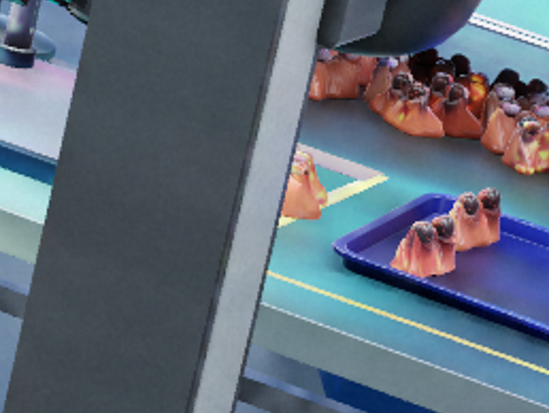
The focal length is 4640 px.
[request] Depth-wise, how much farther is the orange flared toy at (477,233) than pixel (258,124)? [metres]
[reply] ~0.60 meters.
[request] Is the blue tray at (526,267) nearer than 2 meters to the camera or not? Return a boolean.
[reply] False
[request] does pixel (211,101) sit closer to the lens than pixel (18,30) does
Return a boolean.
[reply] True
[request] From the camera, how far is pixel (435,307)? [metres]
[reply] ~3.71 meters.
